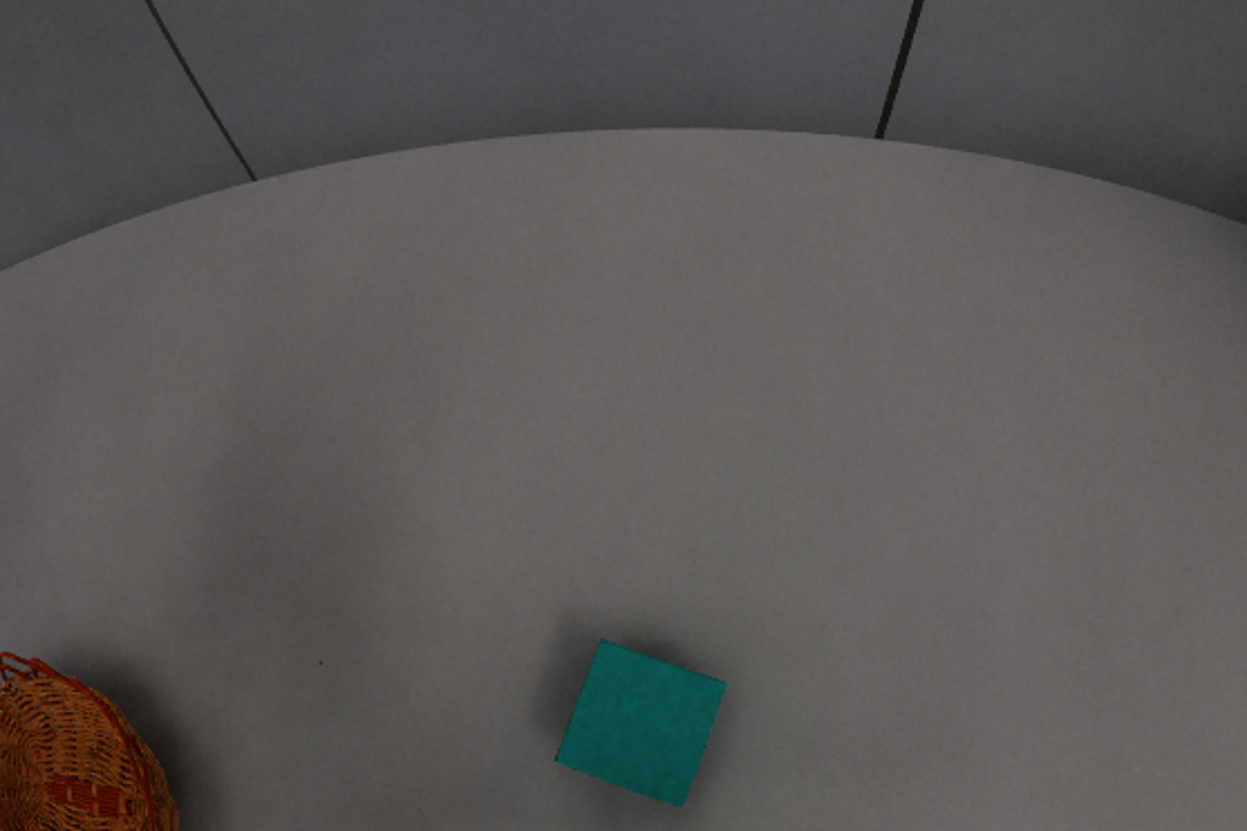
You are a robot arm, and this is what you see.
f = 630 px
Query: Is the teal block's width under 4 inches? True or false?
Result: true
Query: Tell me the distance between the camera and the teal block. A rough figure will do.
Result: about 7 inches
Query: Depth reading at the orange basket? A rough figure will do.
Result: about 7 inches
